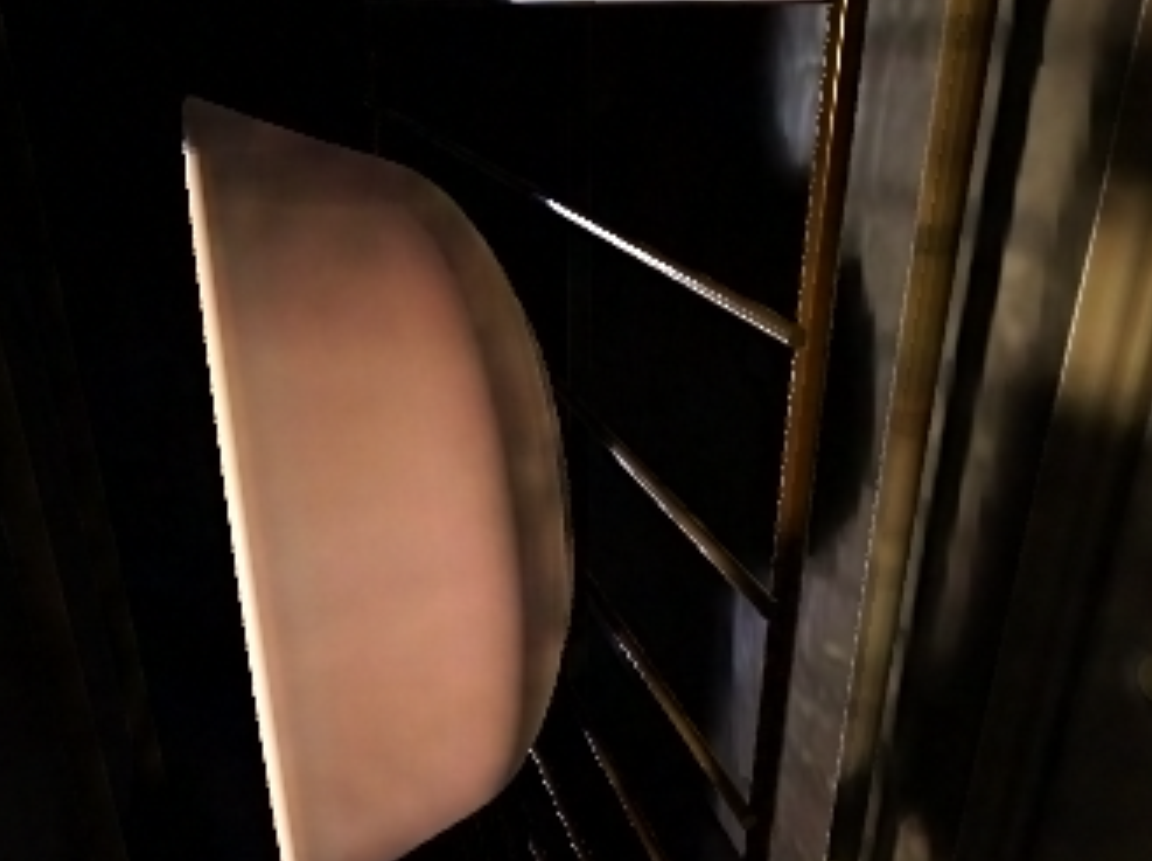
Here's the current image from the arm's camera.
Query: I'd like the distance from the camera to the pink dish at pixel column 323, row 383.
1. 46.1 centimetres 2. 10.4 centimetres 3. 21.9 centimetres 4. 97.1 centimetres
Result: 2.
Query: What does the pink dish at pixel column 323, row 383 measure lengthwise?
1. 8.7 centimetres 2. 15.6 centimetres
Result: 1.
